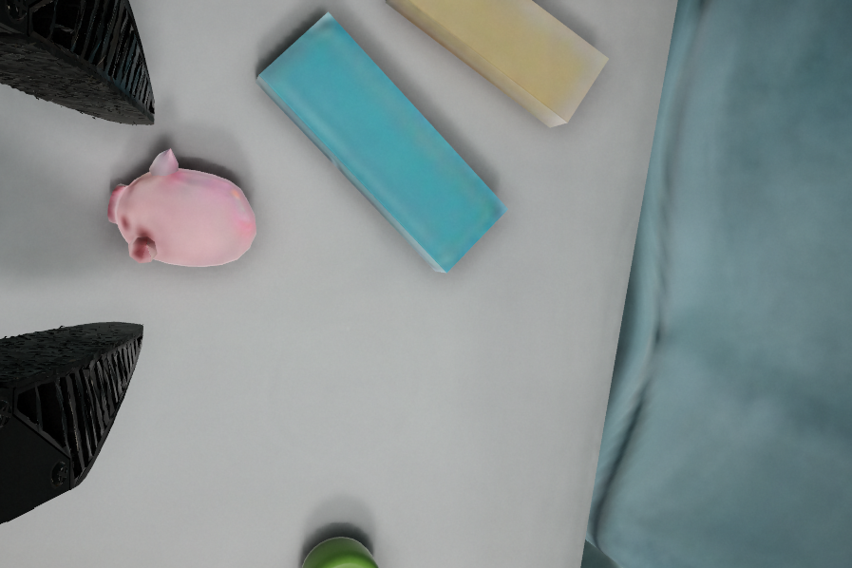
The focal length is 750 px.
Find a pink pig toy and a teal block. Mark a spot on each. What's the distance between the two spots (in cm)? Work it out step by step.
Pink pig toy: at (225, 222), depth ≈ 23.2 cm
Teal block: at (324, 93), depth ≈ 24.8 cm
Offset in the image plane ≈ 5.3 cm
Depth offset = 24.8 - 23.2 = 1.6 cm
Straight-line distance = √(offset in the image plane² + depth offset²) = √(5.3² + 1.6²) = 5.5 cm
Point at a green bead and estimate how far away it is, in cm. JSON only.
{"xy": [341, 556], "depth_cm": 26.0}
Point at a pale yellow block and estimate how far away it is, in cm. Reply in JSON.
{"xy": [523, 64], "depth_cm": 26.5}
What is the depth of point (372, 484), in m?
0.280
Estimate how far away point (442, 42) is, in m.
0.268
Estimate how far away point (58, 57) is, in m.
0.134
